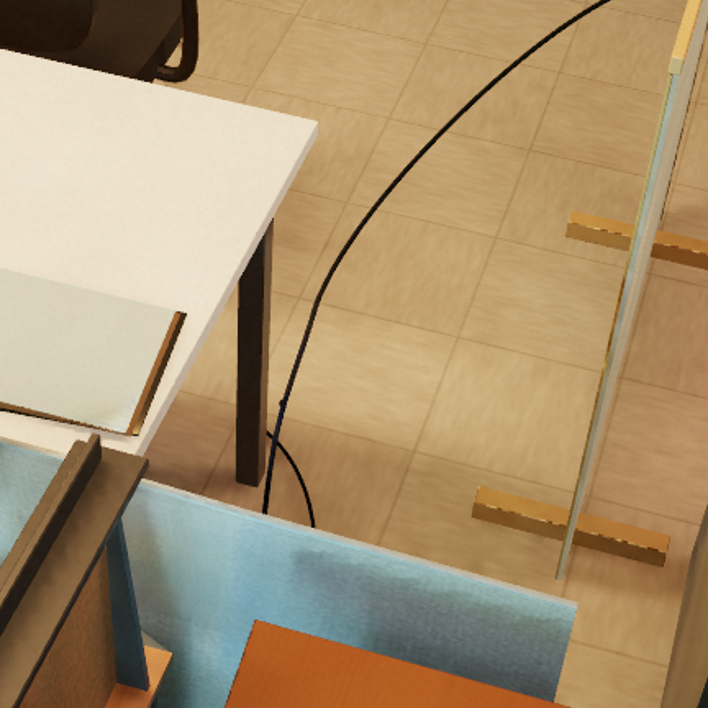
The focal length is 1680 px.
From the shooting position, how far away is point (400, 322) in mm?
3095

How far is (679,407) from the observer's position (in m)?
2.98

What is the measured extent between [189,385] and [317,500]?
343 mm

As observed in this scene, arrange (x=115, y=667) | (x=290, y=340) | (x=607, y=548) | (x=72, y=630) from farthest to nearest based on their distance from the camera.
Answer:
1. (x=290, y=340)
2. (x=607, y=548)
3. (x=115, y=667)
4. (x=72, y=630)

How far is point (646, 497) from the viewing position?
281.2 centimetres

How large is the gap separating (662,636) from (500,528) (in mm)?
319

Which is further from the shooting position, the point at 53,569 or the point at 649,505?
the point at 649,505

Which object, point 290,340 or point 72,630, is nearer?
point 72,630

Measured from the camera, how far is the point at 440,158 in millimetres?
3468

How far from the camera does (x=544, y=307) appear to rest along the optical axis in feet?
10.33

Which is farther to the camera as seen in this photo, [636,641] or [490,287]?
[490,287]

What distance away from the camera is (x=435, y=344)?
3055 mm

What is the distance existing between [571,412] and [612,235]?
1.555 feet

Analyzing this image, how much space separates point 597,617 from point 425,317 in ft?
2.39

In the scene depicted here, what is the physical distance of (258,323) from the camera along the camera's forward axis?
2524 millimetres

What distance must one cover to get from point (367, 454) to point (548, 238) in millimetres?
700

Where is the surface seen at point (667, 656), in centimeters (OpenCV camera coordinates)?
(48.3, 46.5, 257.3)

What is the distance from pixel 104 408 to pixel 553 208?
166.6cm

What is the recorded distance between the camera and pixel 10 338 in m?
1.96

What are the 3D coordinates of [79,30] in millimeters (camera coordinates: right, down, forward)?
(-421, -496, 2596)

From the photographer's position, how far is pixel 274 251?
10.562ft

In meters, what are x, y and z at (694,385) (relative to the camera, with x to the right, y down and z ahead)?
(0.611, 0.057, 3.017)

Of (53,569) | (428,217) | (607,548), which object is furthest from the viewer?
(428,217)
